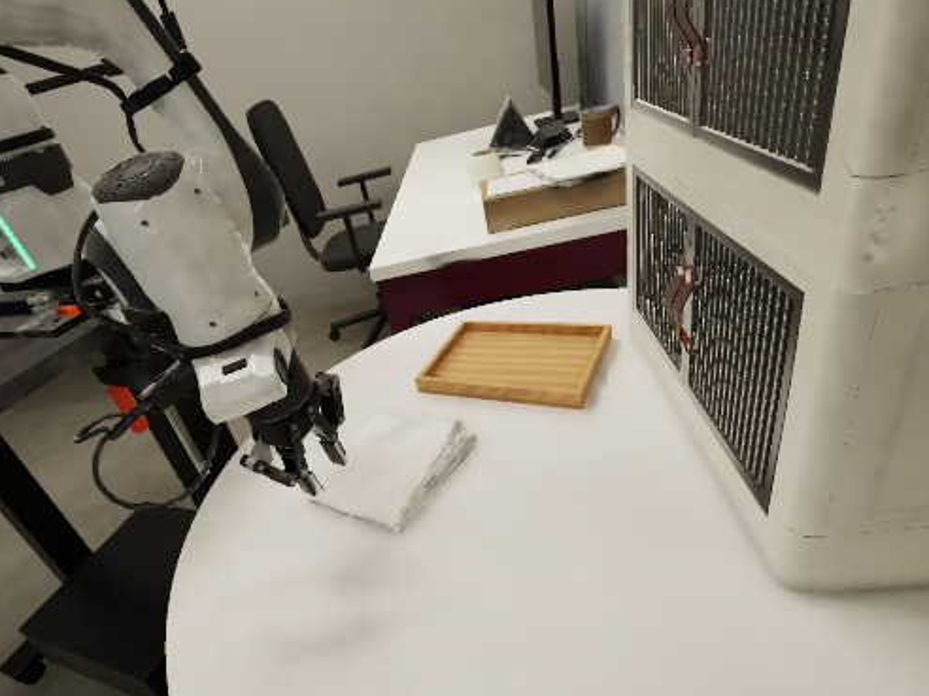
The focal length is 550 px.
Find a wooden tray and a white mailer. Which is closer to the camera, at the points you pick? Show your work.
Wooden tray: at (493, 325), depth ≈ 90.3 cm
White mailer: at (607, 153), depth ≈ 129.0 cm
Comparison: 90.3 < 129.0
Answer: wooden tray
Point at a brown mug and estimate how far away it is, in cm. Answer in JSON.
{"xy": [593, 125], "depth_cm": 167.3}
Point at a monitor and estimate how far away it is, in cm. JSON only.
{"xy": [552, 74], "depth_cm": 191.3}
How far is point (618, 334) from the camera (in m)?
0.827
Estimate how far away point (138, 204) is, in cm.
37.2
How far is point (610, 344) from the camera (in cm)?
81.1
